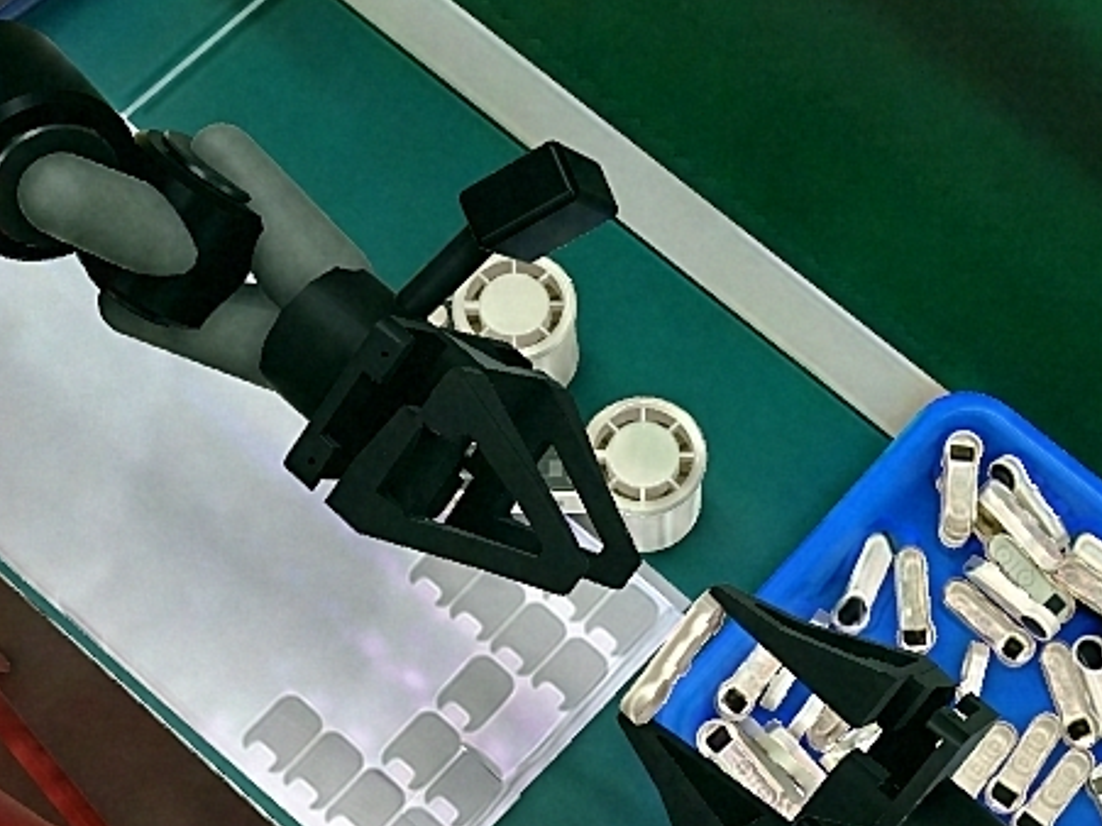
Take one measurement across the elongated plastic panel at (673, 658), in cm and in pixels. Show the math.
Physical size ≈ 5.1 cm
Edges: (630, 718), (715, 603)
Size in pixels = √((715 − 630)² + (718 − 603)²) = 143 px
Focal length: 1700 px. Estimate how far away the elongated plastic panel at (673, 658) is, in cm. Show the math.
Depth = focal length × physical size ÷ size in pixels = 1700 × 5.1 ÷ 143 = 60.6 cm
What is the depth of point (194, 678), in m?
0.801
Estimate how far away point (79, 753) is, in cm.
151.5
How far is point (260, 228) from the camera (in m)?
0.600
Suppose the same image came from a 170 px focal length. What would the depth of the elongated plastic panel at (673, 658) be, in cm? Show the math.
Depth = focal length × physical size ÷ size in pixels = 170 × 5.1 ÷ 143 = 6.1 cm
